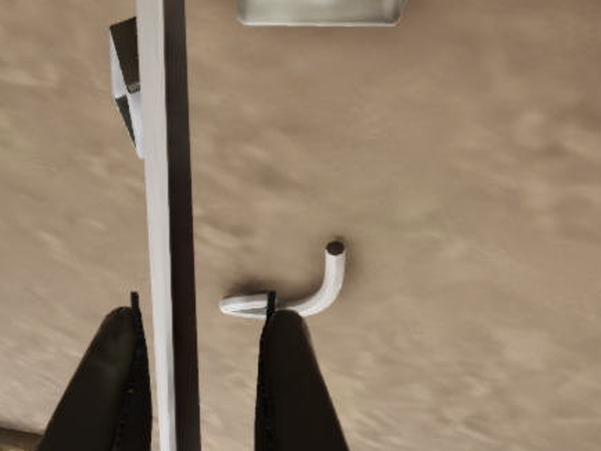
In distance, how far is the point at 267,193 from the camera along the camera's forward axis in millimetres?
337

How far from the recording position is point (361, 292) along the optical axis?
0.373 m

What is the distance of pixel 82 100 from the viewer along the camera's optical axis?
0.322 meters

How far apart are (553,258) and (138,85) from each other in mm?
155

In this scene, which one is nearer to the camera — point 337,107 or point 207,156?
point 337,107

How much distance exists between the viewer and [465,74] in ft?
0.868

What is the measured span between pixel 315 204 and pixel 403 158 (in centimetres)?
4.3

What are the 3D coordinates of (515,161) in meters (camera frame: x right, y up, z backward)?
(0.059, 0.018, -0.288)

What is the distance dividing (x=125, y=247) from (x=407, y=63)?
169 millimetres

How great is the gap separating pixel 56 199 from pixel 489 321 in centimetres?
16.3

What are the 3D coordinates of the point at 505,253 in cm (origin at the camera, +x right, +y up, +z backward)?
(6.4, -0.9, -32.7)

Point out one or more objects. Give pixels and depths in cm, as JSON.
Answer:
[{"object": "bent hook", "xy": [333, 260], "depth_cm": 34.6}, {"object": "long thin plate", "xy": [157, 95], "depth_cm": 14.5}]

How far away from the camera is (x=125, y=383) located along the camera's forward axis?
10.7cm

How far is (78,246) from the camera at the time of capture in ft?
1.337

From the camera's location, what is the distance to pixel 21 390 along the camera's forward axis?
578 millimetres

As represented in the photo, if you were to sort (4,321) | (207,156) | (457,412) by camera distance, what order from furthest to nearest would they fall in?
(4,321), (457,412), (207,156)

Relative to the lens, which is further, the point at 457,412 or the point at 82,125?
the point at 457,412

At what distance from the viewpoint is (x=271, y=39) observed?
0.898 ft
